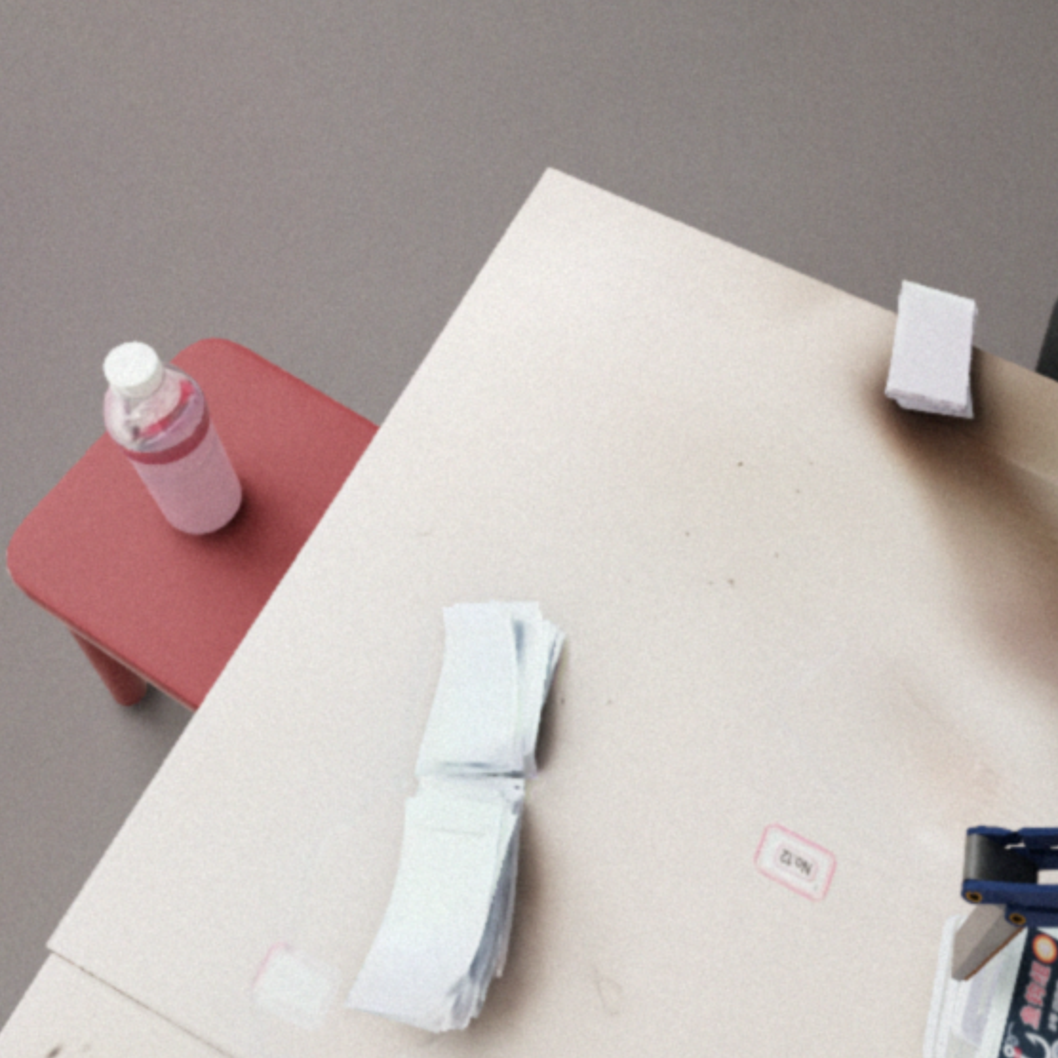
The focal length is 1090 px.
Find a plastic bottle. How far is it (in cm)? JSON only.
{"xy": [193, 446], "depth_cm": 77.9}
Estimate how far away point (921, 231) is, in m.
1.682
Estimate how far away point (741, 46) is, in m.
1.846
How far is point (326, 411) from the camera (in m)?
0.967
